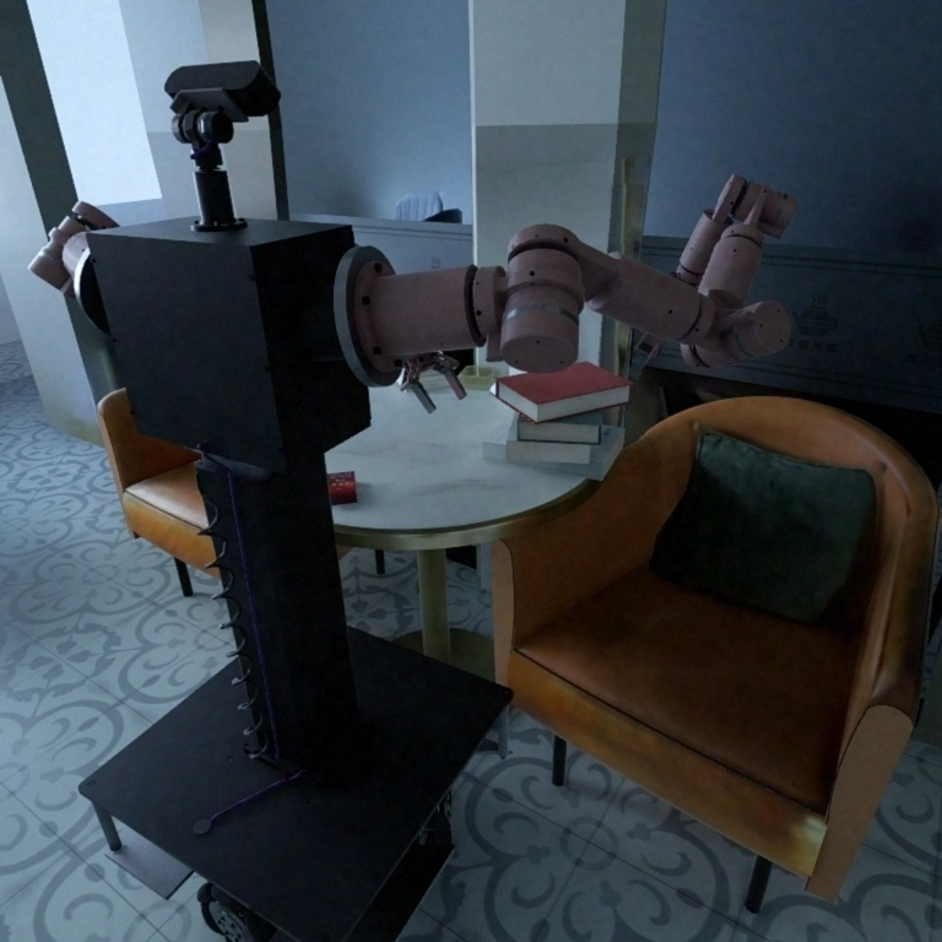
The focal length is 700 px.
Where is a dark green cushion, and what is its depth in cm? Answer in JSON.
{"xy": [790, 515], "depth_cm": 142.4}
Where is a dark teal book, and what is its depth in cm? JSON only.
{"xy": [573, 431], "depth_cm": 126.8}
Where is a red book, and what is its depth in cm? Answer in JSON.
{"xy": [575, 385], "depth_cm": 130.9}
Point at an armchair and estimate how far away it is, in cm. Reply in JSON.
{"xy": [688, 729], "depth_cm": 117.7}
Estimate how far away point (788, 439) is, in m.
1.49
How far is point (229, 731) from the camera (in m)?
1.31
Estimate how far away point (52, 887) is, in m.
1.38
